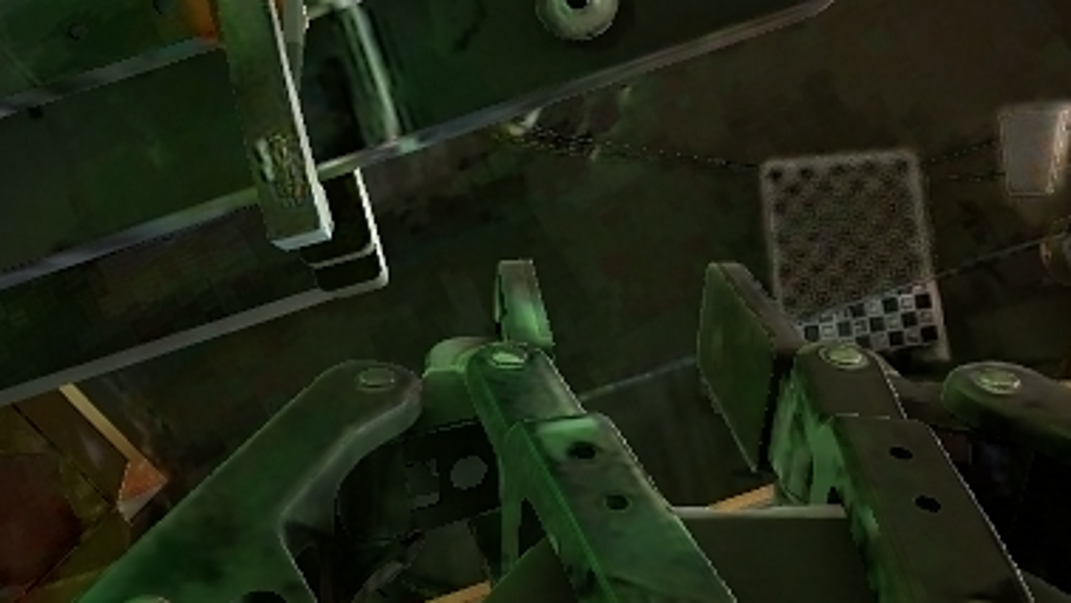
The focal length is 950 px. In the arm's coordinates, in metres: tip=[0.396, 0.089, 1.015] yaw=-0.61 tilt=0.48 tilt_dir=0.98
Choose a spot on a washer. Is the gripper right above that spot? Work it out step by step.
Washer: pixel (576, 21)
Going straight down, the gripper lands at: (474, 343)
Error right in the image ≈ 0.006 m
Error up in the image ≈ 0.088 m
Image right, in the arm's axes = (cos(yaw), sin(yaw)) = (cos(-0.61), sin(-0.61)) = (0.820, -0.573)
Image up, in the arm's axes = (-sin(yaw), cos(yaw)) = (0.573, 0.820)
Move = error right × image right + error up × image up = 0.006 × (0.820, -0.573) + 0.088 × (0.573, 0.820) = (0.055, 0.069) m
New position = tip + move = (0.396, 0.089) + (0.055, 0.069) = (0.451, 0.158) m
Length of the move = √(0.055² + 0.069²) = 0.088 m
Lined up (within 0.02 m)? 0.088 ≥ 0.02, so no
